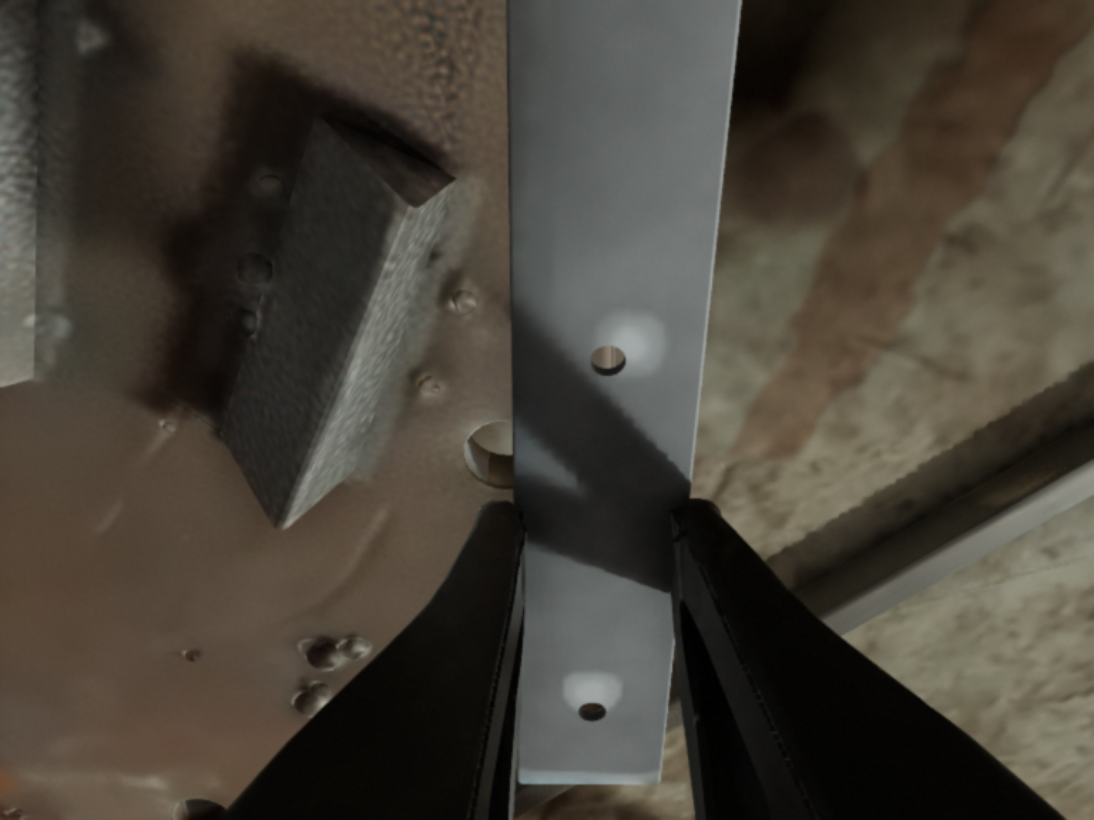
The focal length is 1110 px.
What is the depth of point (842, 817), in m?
0.079
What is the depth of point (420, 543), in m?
0.236
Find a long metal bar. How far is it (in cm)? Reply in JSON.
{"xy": [959, 528], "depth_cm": 32.2}
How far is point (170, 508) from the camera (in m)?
0.230
